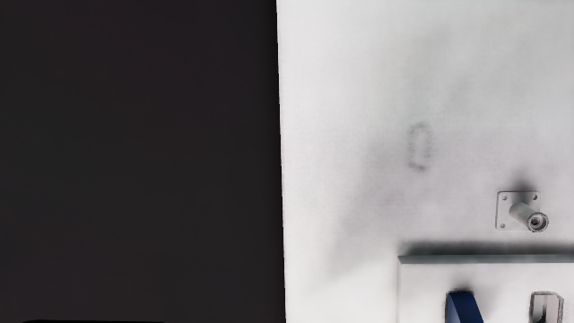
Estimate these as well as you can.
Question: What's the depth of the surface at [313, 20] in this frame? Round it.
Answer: 17 centimetres.

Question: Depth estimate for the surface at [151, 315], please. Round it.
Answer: 20 centimetres.

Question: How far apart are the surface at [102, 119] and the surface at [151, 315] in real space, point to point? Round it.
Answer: 10 centimetres.

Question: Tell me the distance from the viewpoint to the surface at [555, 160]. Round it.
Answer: 17 centimetres.

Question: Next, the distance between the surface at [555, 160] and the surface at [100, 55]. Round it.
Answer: 20 centimetres.

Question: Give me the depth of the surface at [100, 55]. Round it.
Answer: 18 centimetres.

